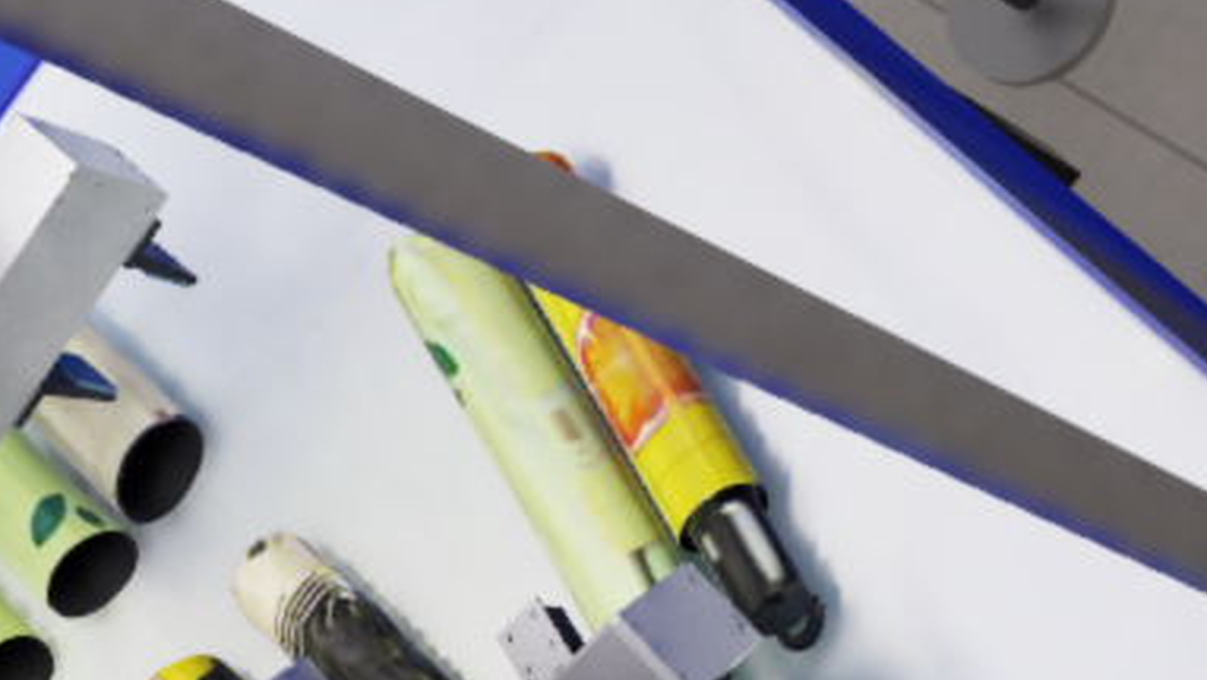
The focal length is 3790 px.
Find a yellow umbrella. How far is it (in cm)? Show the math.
Location: (769, 580)
Opposite edges: (711, 494), (807, 647)
Size in pixels = √((807 − 711)² + (647 − 494)²) = 181 px
Real size ≈ 7.6 cm
Distance from the camera = focal length × real size ÷ size in pixels = 3790 × 7.6 ÷ 181 = 159.1 cm
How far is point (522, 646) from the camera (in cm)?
159.0
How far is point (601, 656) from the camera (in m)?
1.488
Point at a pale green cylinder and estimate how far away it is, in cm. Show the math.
Location: (592, 485)
Opposite edges: (483, 443), (580, 387)
Size in pixels = √((580 − 483)² + (443 − 387)²) = 112 px
Real size ≈ 5.1 cm
Distance from the camera = focal length × real size ÷ size in pixels = 3790 × 5.1 ÷ 112 = 172.6 cm
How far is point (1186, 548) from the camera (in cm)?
85.5
